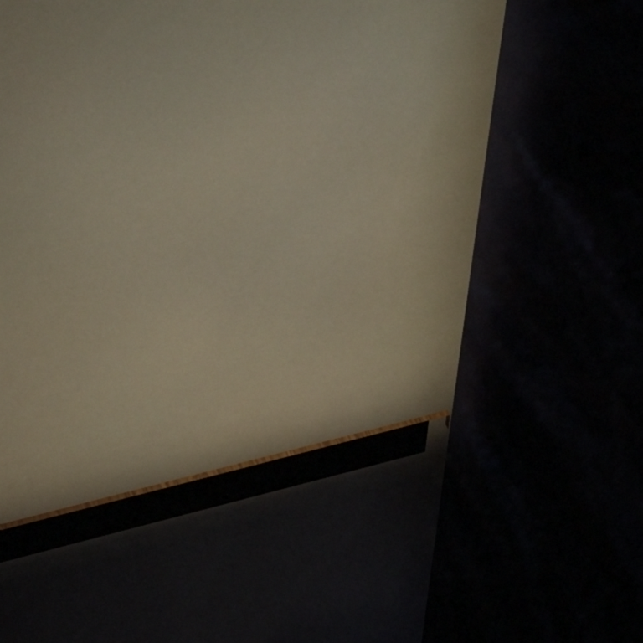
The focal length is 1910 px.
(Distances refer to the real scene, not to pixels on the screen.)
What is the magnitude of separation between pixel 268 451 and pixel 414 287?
6.42 inches

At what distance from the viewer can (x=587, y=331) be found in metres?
1.131

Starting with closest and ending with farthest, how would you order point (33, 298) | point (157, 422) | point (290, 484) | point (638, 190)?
point (638, 190), point (33, 298), point (157, 422), point (290, 484)

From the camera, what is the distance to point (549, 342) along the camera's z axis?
1.187 meters

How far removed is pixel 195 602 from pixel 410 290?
31.4 cm

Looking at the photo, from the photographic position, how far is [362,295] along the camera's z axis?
1.264 metres

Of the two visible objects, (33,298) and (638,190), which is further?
(33,298)

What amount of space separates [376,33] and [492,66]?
0.295ft

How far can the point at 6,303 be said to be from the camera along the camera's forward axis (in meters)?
1.152

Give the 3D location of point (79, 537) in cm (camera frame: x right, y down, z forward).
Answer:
(-16.9, 15.1, 132.6)

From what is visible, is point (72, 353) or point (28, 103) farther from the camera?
point (72, 353)

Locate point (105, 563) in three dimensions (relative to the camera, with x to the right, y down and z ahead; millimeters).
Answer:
(-153, 172, 1356)

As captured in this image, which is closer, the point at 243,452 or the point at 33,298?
the point at 33,298

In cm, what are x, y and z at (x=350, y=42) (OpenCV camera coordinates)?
(1.7, -16.3, 111.2)

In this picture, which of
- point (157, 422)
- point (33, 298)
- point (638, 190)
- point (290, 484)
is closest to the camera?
point (638, 190)

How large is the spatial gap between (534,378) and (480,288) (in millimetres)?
85

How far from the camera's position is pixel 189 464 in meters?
1.316

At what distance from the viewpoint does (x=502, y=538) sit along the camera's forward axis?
4.406ft

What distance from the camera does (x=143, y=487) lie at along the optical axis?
131.5cm

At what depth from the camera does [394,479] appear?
1.413 m

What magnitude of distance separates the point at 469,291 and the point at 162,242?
24.0 cm

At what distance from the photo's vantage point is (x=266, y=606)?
1.463m

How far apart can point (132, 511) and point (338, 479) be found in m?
0.157
